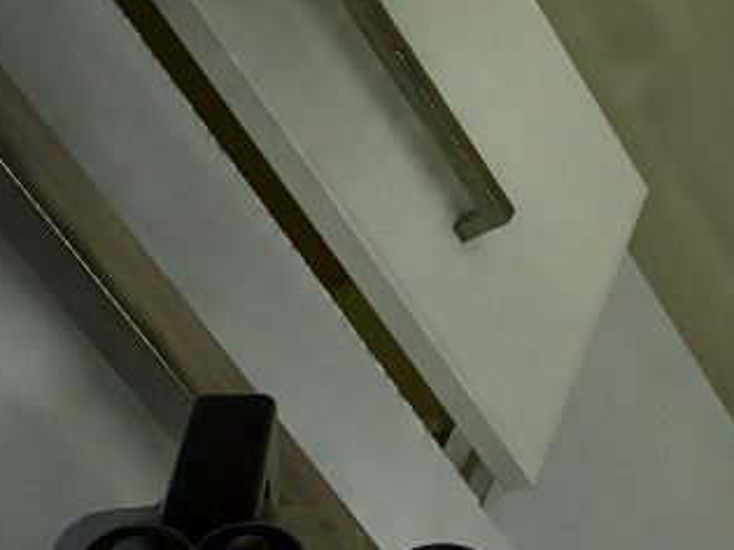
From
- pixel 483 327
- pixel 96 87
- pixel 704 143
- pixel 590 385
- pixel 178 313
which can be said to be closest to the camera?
pixel 178 313

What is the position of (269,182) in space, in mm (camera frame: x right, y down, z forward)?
(-77, -72, 936)

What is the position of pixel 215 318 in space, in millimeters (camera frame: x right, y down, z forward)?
(-33, 9, 258)

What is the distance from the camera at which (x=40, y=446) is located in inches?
8.38

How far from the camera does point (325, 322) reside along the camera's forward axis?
0.938 ft

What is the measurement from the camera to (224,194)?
0.27 meters

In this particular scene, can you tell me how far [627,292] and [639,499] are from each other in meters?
0.16

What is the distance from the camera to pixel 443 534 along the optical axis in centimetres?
29.4

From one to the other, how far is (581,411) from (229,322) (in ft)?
1.74

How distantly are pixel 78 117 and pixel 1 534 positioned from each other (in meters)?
0.09

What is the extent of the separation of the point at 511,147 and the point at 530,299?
3.95 inches

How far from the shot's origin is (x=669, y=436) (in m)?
0.84

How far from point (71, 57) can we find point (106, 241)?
6.8 cm

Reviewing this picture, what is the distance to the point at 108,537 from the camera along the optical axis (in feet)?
0.40

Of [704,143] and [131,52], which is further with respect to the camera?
[704,143]

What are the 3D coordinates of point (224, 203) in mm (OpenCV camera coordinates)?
(-32, -16, 272)

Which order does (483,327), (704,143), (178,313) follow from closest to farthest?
(178,313) < (483,327) < (704,143)

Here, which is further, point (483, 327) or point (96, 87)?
point (483, 327)

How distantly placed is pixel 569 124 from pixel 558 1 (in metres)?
0.17

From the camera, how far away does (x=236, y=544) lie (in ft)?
0.39

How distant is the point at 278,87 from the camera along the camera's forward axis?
0.56m

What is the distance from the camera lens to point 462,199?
65.5 cm
